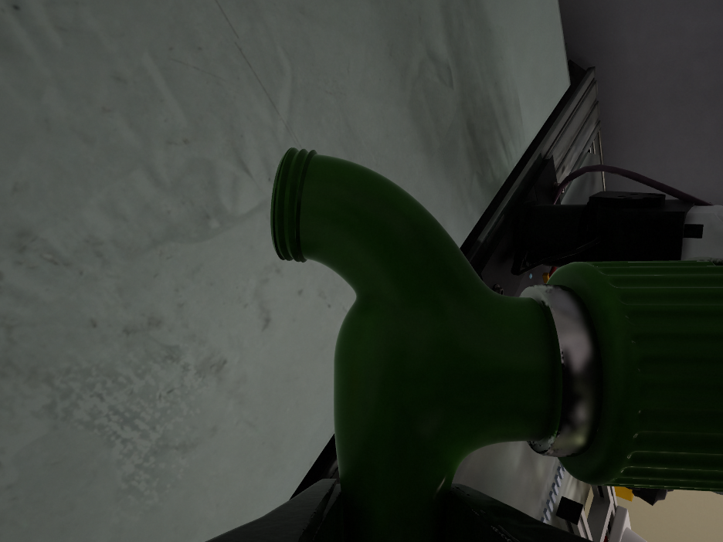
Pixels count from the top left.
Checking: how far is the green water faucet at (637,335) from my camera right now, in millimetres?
59 mm

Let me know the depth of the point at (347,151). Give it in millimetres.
272 mm

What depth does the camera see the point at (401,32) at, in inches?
11.8 in

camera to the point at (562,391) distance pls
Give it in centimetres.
6.2 cm

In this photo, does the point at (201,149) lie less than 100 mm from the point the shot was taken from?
no

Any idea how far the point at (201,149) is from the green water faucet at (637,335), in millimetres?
193 mm

